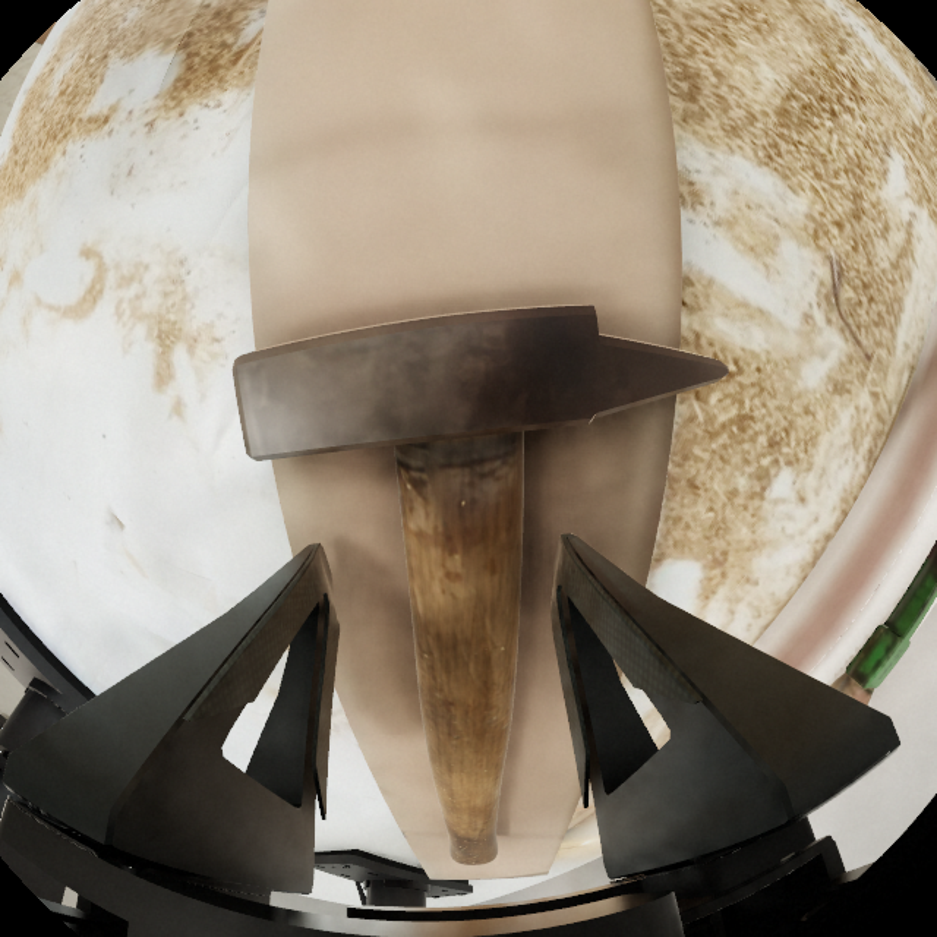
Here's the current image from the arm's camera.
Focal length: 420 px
Question: Does the end effector have to travel left to line up with point [284, 299]?
Answer: yep

Question: How far must the fingertips go to be at point [303, 532]?
Answer: 1.5 in

Question: What's the along-axis gap between the gripper tips and point [284, 299]?
Answer: 0.9 in

Question: Is point [860, 545] right of the gripper or left of it?
Answer: right

Question: How deep is point [860, 545] relative to the fingertips, in the gripper's pointing direction?
Answer: 0.3 in

